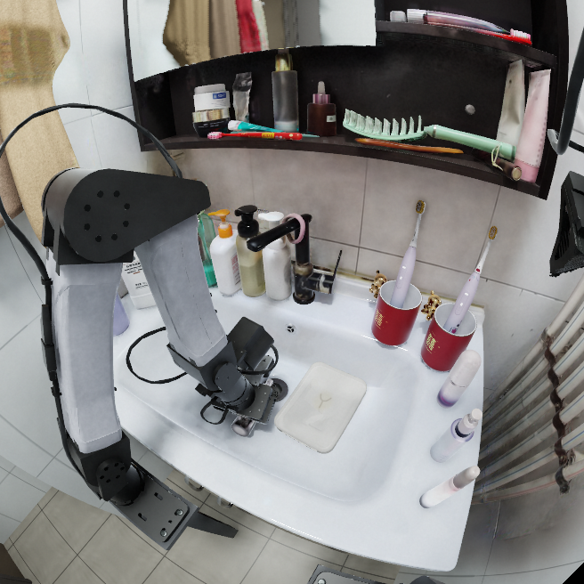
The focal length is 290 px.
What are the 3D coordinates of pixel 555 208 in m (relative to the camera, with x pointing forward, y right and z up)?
(0.355, 0.480, 0.140)

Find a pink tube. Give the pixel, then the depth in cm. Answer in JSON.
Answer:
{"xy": [538, 104], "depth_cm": 21.0}

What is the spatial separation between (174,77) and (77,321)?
1.991 feet

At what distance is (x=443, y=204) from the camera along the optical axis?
18.20 inches

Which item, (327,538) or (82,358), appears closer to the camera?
(82,358)

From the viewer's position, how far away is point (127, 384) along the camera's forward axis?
1.681ft

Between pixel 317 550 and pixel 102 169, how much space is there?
1241 mm

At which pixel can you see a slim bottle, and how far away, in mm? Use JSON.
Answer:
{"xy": [432, 498], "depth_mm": 270}

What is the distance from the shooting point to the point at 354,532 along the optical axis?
27.8cm

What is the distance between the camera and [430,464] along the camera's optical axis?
344 mm

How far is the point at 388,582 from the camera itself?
63.8 cm

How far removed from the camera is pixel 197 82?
48.1 cm

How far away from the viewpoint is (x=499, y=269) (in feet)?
1.561

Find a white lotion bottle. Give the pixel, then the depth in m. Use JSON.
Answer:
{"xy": [222, 262], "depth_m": 0.601}

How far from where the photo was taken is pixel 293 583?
0.667m

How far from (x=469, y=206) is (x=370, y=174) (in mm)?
195

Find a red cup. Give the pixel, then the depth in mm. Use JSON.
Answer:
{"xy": [392, 331], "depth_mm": 501}

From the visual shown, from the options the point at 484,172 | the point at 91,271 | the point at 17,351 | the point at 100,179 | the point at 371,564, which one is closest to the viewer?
the point at 100,179

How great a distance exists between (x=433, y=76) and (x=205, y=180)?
55.8 centimetres

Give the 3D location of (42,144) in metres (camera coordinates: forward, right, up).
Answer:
(0.287, -0.389, 0.226)

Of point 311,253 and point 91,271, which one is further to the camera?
point 311,253
